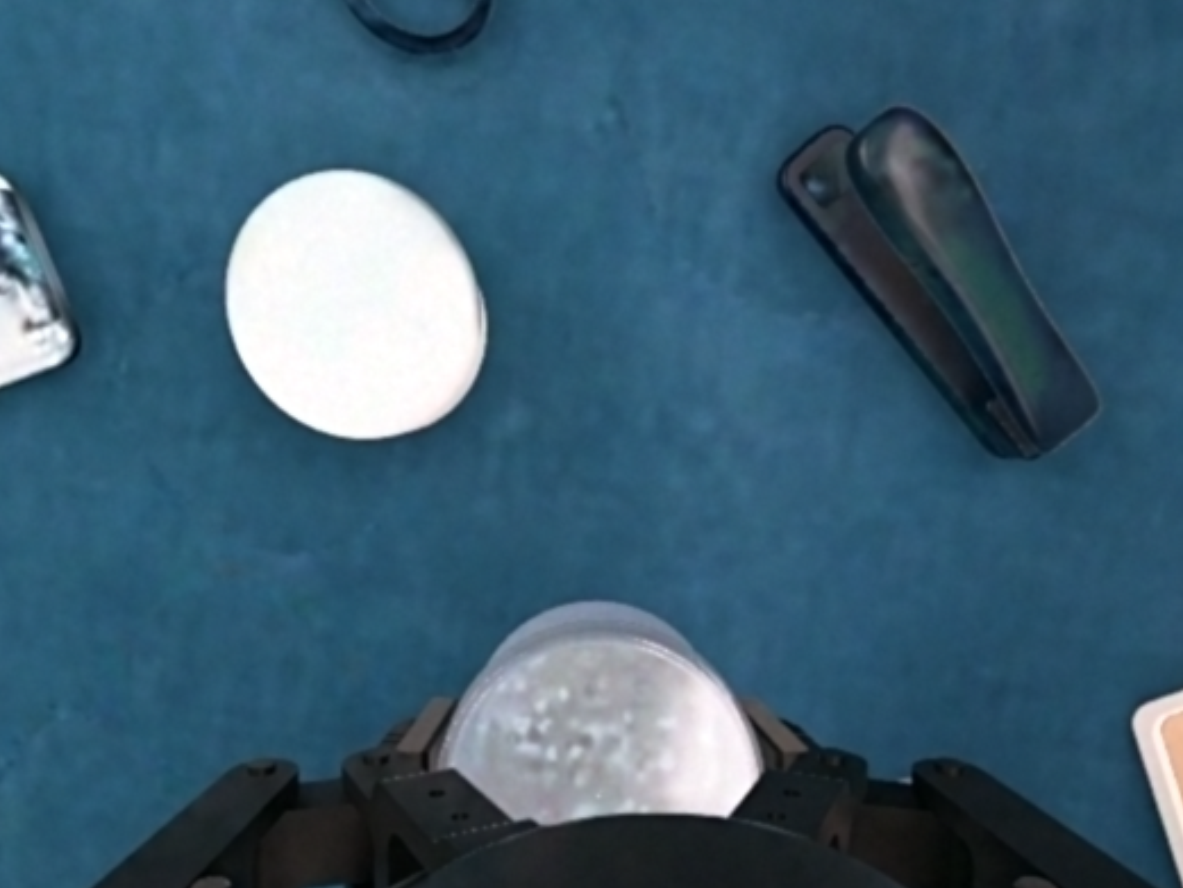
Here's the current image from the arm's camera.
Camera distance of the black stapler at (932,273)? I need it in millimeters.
259 millimeters from the camera.
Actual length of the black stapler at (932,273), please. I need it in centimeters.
I'd put the black stapler at (932,273) at 12.2 centimeters.
